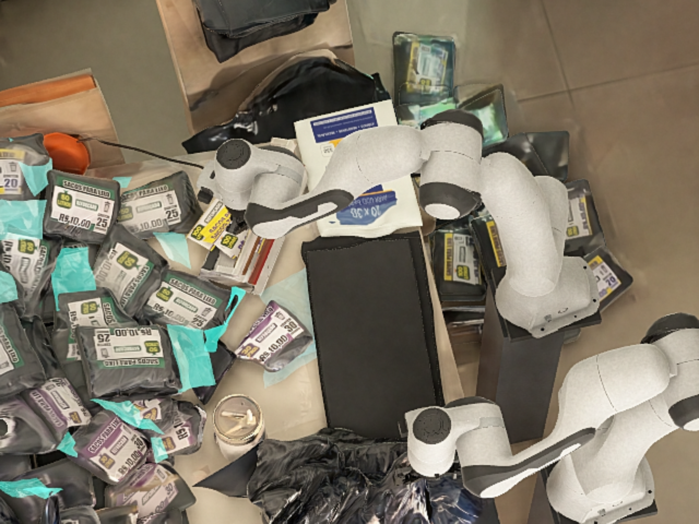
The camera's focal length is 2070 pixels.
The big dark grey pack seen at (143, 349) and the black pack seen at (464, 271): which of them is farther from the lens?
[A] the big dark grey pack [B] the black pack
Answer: [B]
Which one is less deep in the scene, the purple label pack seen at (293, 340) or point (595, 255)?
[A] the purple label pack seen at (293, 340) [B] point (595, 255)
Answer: [A]
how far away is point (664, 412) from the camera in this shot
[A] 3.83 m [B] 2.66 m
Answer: [A]
